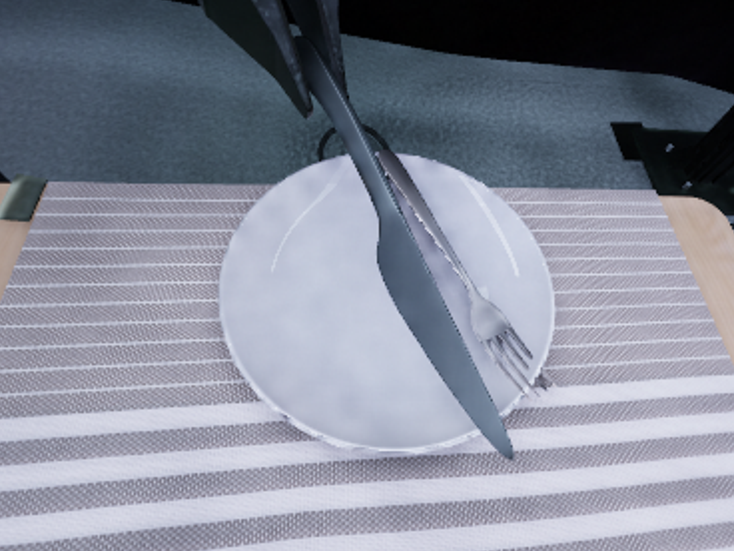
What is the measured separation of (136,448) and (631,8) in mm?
1216

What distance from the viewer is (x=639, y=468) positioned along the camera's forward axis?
9.37 inches

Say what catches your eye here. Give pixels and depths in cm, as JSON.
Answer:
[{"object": "silver fork", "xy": [485, 328], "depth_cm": 26.2}, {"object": "table knife", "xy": [397, 246], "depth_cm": 19.5}]

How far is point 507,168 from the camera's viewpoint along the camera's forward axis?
1.131 metres

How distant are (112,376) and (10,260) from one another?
0.348 ft

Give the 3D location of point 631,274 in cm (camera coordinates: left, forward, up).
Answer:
(-19.3, 29.6, 0.1)

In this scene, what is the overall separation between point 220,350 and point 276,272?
56 millimetres

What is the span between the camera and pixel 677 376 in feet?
0.864

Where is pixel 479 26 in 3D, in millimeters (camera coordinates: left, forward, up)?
(-275, 983, 588)

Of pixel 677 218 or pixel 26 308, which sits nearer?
pixel 26 308

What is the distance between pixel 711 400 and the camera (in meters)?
0.257

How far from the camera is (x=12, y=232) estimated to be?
0.961ft

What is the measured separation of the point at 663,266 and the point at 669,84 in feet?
4.724

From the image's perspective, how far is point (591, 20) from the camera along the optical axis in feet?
3.118

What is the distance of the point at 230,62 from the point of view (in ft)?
4.136

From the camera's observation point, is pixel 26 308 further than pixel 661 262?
No

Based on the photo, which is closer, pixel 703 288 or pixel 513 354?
pixel 513 354

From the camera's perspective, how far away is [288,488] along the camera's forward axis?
229 millimetres
